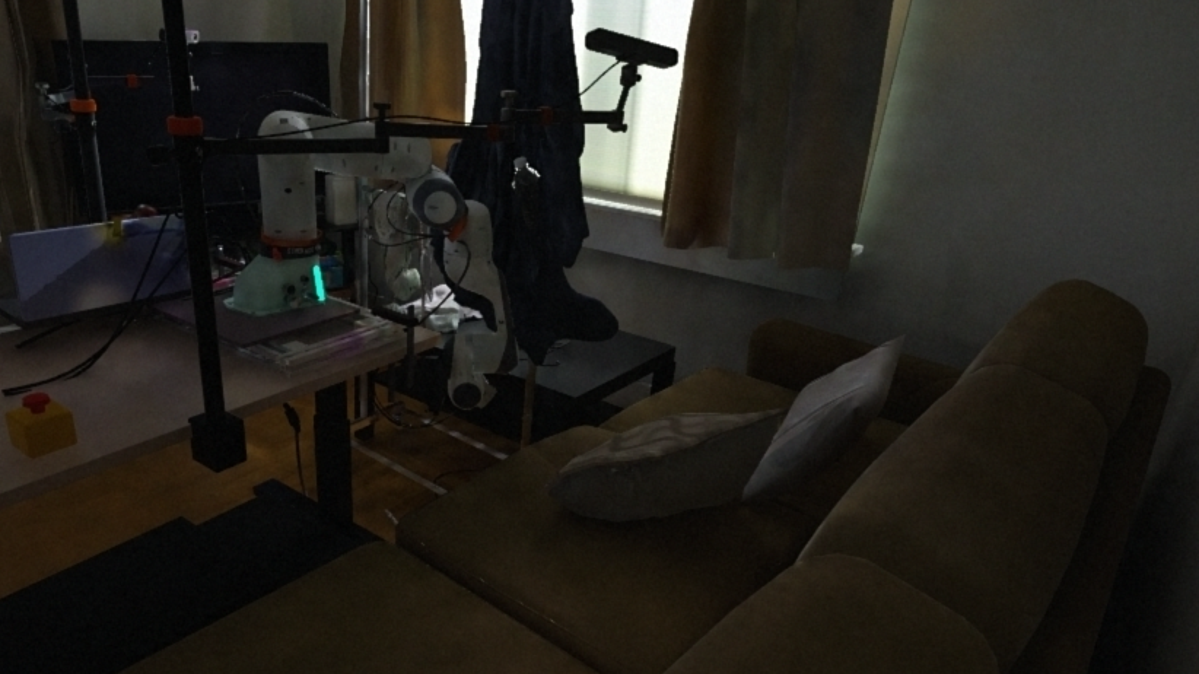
(1) Need the closer of the clothes rack seen at (363, 114) and the light grey pillow seen at (807, 455) to the camera.
Solution: The light grey pillow is closer to the camera.
(2) Hey, how wide's the patterned pillow seen at (642, 489)?
Solution: The patterned pillow seen at (642, 489): about 0.6 ft.
(3) The patterned pillow seen at (642, 489), length end to end?
Solution: 1.4 ft.
(4) Give the 3D distance separating the patterned pillow seen at (642, 489) and the light grey pillow seen at (807, 455).
Solution: Just about 1.4 ft.
(5) Camera distance of the patterned pillow seen at (642, 489)?
Solution: Somewhere near 4.2 ft.
